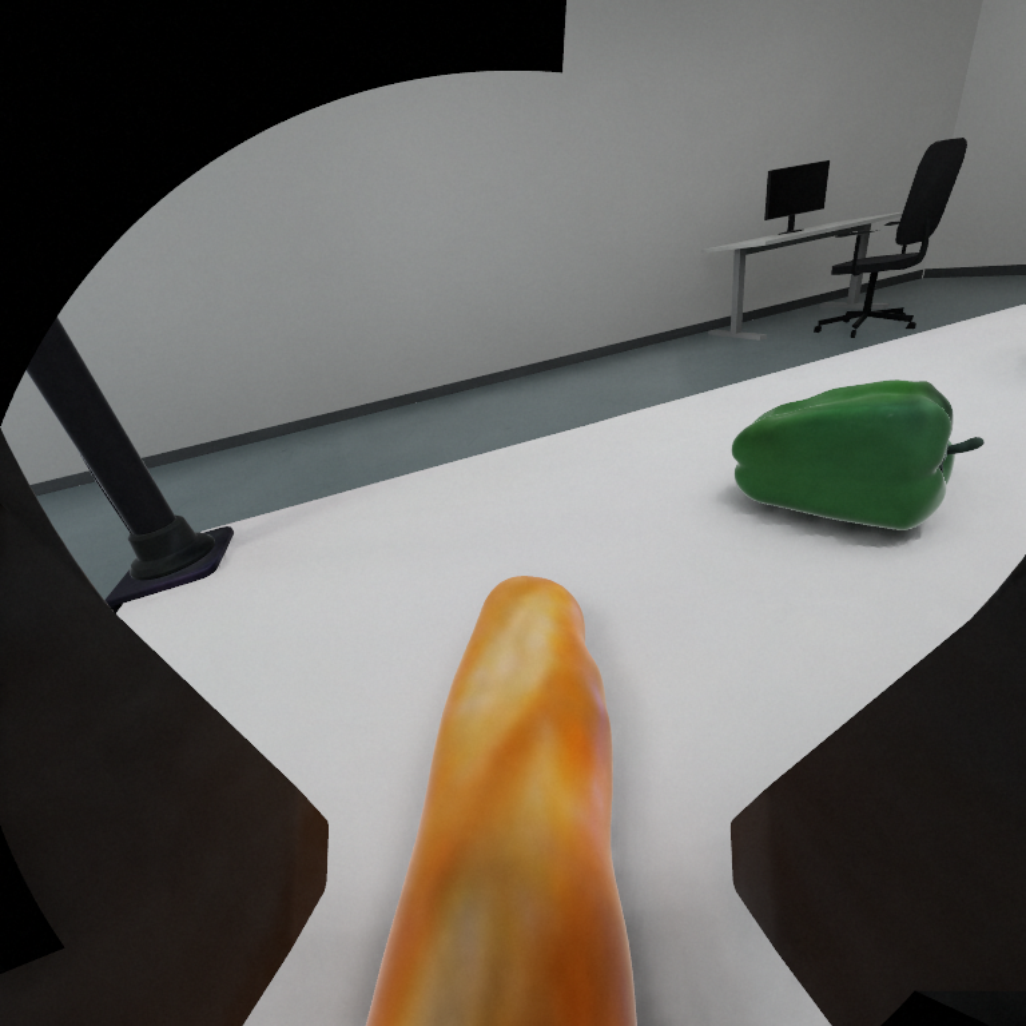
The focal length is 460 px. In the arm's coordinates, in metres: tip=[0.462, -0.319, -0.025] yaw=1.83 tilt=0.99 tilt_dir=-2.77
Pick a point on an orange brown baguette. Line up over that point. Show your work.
Orange brown baguette: pixel (490, 891)
Where the gripper would land: (544, 901)
Gap right in the image: about -0.011 m
Gap up in the image: about 0.002 m
Image right, in the arm's axes = (cos(yaw), sin(yaw)) = (cos(1.83), sin(1.83)) = (-0.256, 0.967)
Image up, in the arm's axes = (-sin(yaw), cos(yaw)) = (-0.967, -0.256)
Move = gap right * image right + gap up * image up = -0.011 * (-0.256, 0.967) + 0.002 * (-0.967, -0.256) = (0.001, -0.011) m
Target = tip + move = (0.462, -0.319) + (0.001, -0.011) = (0.463, -0.330) m
Distance to move = sqrt(0.001^2 + (-0.011)^2) = 0.011 m
Already lined up (within 0.02 m)? 0.011 < 0.02, so yes
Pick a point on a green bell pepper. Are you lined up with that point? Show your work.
Green bell pepper: pixel (815, 462)
Where the gripper would land: (544, 901)
Gap right in the image: about 0.145 m
Gap up in the image: about 0.167 m
Image right, in the arm's axes = (cos(yaw), sin(yaw)) = (cos(1.83), sin(1.83)) = (-0.256, 0.967)
Image up, in the arm's axes = (-sin(yaw), cos(yaw)) = (-0.967, -0.256)
Move = gap right * image right + gap up * image up = 0.145 * (-0.256, 0.967) + 0.167 * (-0.967, -0.256) = (-0.199, 0.097) m
Target = tip + move = (0.462, -0.319) + (-0.199, 0.097) = (0.263, -0.222) m
Distance to move = sqrt((-0.199)^2 + 0.097^2) = 0.221 m
Lined up (within 0.02 m)? 0.221 >= 0.02, so no
